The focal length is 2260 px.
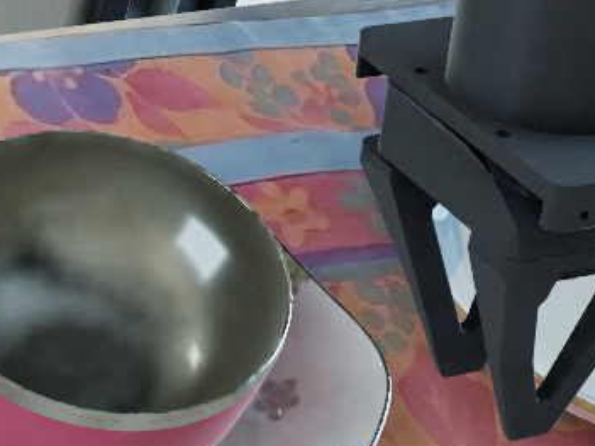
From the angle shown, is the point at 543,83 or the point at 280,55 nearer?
the point at 543,83

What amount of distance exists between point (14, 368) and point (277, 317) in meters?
0.088

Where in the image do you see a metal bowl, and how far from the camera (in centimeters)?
(39,363), 74.2 centimeters

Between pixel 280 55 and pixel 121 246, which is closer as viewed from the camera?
pixel 121 246

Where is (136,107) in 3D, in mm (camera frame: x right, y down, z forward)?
(-62, -45, 876)

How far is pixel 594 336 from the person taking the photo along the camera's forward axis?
0.633m

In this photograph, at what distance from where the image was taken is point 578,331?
63.8cm

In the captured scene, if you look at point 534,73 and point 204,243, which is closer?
point 534,73

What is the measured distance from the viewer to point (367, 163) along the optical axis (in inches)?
25.28

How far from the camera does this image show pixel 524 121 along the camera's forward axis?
1.944 ft

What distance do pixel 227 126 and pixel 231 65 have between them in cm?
3.8

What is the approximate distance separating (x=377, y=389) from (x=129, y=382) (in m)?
0.083

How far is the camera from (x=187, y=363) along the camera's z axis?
75.2 centimetres

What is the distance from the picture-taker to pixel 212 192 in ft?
2.480

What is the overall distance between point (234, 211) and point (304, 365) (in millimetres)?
61

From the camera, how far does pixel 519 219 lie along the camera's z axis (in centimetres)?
58.5

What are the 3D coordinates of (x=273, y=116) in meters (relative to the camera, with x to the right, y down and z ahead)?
(-0.009, -0.042, 0.891)

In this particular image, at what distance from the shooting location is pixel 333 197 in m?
0.859
